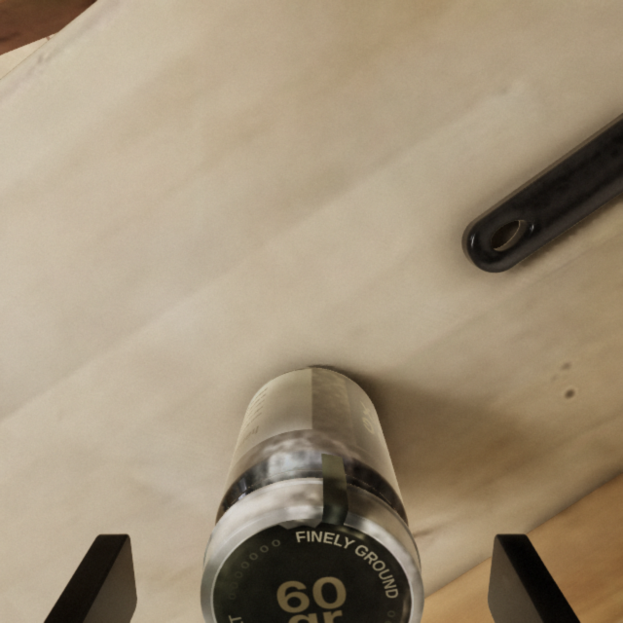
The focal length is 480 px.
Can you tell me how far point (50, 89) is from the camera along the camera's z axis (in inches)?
6.51

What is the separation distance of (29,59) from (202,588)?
0.567 ft

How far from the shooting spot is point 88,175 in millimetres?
172

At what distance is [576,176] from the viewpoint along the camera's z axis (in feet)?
0.520

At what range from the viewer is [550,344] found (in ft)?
0.613

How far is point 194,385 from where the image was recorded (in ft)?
0.631

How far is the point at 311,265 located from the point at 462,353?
69 mm

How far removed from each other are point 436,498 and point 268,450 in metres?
0.105

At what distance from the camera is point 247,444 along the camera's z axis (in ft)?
0.479

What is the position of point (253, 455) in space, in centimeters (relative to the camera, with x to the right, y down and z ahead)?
(-1.6, 4.0, 13.6)

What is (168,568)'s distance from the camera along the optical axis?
214 mm

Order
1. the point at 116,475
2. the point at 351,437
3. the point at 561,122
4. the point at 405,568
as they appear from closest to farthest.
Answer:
the point at 405,568
the point at 351,437
the point at 561,122
the point at 116,475

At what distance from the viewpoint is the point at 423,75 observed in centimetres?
16.3

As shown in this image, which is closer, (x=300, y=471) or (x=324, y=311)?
(x=300, y=471)

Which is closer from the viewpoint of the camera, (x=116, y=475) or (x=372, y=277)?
(x=372, y=277)

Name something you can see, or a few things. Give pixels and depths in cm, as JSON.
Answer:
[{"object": "black handled spoon", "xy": [603, 158], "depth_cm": 15.7}]

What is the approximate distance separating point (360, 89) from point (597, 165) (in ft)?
0.269

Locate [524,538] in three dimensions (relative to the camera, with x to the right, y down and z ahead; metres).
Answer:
(0.048, 0.052, 0.110)
